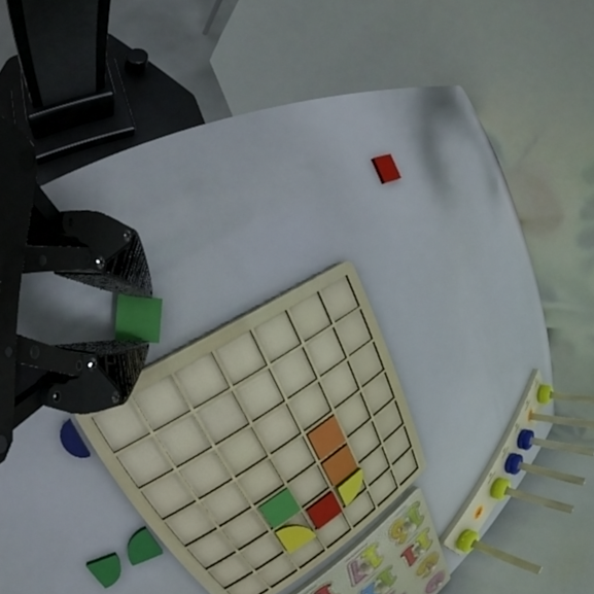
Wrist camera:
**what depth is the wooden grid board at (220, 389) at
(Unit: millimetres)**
218 mm

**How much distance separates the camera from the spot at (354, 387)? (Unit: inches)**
10.6 in

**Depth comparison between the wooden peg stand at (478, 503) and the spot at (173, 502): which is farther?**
the wooden peg stand at (478, 503)

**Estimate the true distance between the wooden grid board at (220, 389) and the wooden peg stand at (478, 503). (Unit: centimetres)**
38.4 cm

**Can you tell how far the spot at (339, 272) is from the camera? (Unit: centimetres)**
26.6 cm

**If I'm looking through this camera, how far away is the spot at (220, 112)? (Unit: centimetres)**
101.7 cm

